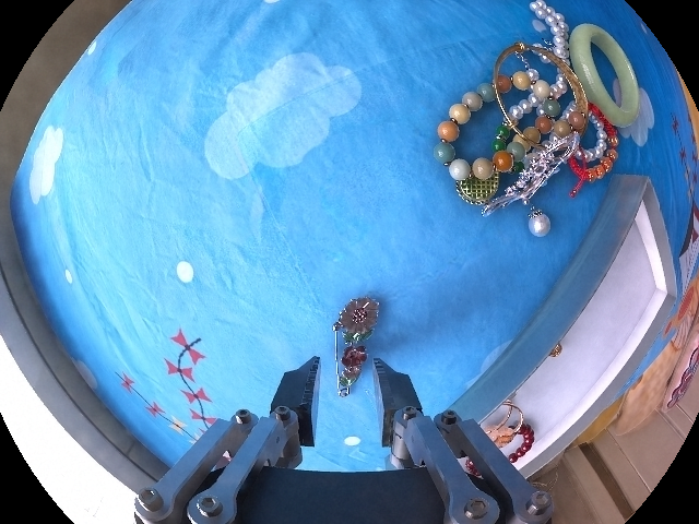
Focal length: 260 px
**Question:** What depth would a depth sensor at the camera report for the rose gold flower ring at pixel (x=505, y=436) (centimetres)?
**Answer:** 14.9 cm.

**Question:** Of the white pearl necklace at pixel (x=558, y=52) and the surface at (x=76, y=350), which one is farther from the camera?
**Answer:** The surface at (x=76, y=350).

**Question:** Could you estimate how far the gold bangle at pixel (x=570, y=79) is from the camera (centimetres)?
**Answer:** 8.4 cm.

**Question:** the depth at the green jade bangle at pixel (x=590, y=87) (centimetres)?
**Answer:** 8.8 cm.

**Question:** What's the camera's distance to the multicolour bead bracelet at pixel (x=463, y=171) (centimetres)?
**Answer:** 10.7 cm.

